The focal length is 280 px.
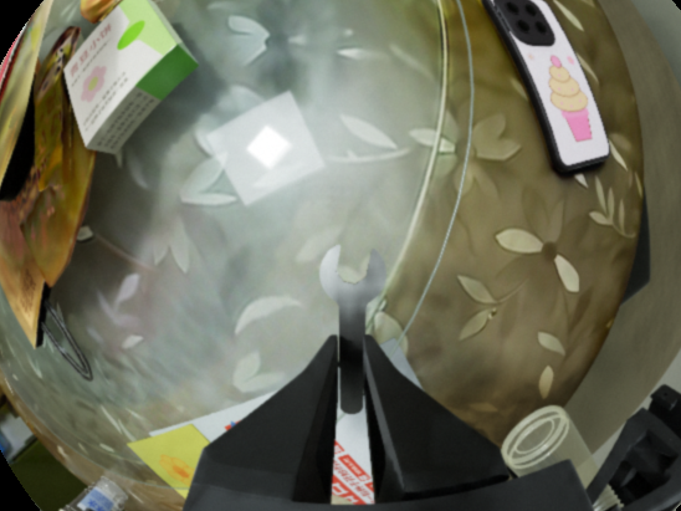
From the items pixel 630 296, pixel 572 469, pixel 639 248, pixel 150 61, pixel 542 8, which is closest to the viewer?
pixel 572 469

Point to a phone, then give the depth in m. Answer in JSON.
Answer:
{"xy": [573, 97], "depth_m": 0.146}

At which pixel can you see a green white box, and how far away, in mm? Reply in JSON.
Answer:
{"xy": [106, 102], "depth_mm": 113}

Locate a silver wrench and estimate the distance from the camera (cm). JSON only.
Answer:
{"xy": [347, 294], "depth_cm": 10.8}

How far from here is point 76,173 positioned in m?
0.135

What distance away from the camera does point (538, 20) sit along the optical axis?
0.437 feet

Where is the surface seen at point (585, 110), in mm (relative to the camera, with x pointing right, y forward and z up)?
(203, 146, 124)

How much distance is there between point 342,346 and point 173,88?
188 mm

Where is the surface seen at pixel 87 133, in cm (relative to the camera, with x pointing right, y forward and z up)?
(-16.4, 11.6, 7.7)

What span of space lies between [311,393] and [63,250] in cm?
22.8

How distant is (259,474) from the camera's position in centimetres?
3.5

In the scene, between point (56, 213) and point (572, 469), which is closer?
point (572, 469)

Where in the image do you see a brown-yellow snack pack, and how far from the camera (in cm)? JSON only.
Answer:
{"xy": [59, 153], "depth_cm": 13.0}

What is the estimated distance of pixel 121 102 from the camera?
114mm

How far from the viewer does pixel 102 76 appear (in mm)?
110

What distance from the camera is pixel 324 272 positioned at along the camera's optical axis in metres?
0.107

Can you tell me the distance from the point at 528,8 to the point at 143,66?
29.2cm

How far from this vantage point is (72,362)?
17.2 cm

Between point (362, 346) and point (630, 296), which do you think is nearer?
point (362, 346)

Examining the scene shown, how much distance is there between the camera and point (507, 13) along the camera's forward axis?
0.135m

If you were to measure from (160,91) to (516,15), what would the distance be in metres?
0.272
